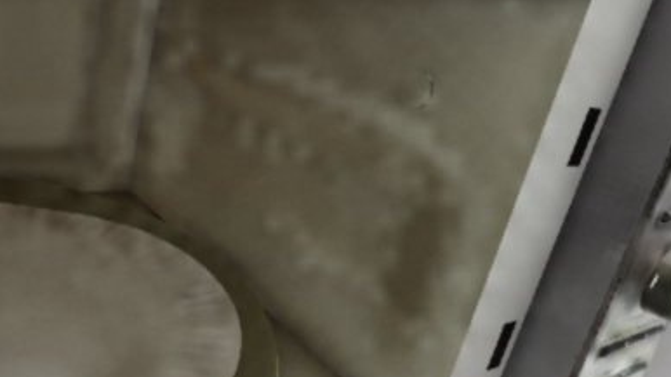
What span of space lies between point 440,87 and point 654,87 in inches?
3.05

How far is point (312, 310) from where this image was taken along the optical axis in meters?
0.33

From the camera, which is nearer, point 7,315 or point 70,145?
point 7,315

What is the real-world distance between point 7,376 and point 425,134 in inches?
7.59

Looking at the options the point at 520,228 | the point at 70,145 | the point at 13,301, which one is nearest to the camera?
the point at 520,228

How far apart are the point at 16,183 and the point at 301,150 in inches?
7.69

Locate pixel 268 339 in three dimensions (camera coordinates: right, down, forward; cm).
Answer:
(-3.2, 7.2, 30.7)

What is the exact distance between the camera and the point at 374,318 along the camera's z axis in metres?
0.31

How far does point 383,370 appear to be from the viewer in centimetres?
29.8

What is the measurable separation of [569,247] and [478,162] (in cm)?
5.9

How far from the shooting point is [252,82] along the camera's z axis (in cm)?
35.9

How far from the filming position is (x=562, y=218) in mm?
281

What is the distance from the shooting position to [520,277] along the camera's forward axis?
27.7 centimetres

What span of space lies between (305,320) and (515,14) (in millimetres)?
178

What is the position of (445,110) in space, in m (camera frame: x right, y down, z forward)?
(0.044, -0.032, 0.269)

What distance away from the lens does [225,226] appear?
1.279 ft

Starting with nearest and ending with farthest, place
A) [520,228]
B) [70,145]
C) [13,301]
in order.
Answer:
[520,228]
[13,301]
[70,145]

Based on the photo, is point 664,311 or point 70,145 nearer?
point 664,311

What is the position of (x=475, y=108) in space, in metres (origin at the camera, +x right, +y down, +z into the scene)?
(0.054, -0.031, 0.260)

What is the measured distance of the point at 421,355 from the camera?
11.09 inches

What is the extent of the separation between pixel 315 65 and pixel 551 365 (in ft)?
0.57

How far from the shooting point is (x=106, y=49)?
42.8 centimetres
